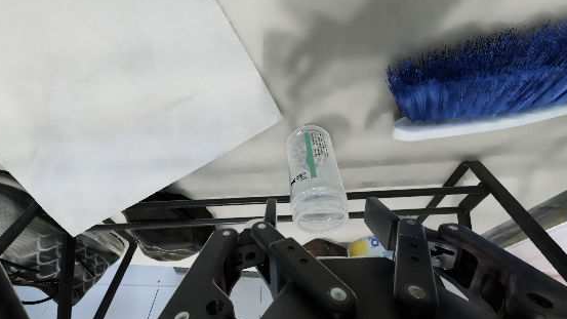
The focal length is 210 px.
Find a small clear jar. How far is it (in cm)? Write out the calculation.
Position in the image: (309, 147)
Endpoints: (307, 125), (323, 233)
Size in pixels = sqrt((323 - 307)^2 + (233 - 125)^2) = 109 px
Actual size ≈ 10.6 cm
Depth = focal length * actual size / size in pixels = 210 * 10.6 / 109 = 20.4 cm
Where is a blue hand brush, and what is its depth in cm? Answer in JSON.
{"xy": [452, 91], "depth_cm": 15.4}
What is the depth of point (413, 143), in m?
0.237
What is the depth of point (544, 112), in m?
0.165
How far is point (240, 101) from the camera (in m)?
0.186
